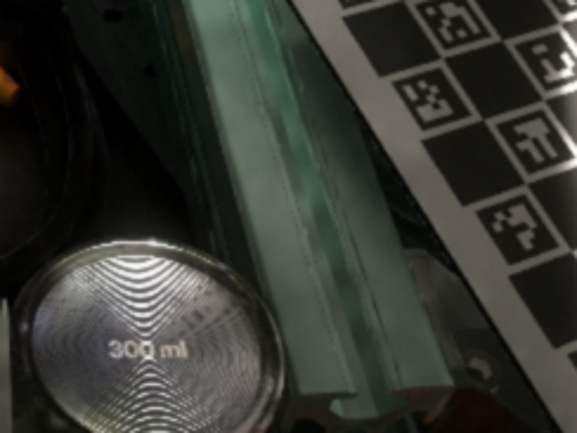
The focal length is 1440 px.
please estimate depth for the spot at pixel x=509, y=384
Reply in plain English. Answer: 381 millimetres from the camera.
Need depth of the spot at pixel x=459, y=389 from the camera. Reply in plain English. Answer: The spot at pixel x=459, y=389 sits about 335 millimetres away.
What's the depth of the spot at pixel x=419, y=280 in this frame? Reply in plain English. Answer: Depth: 352 millimetres.
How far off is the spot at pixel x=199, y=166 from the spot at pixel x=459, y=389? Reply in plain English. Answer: Around 97 millimetres.
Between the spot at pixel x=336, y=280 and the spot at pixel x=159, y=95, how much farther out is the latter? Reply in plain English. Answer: 63 millimetres more distance.
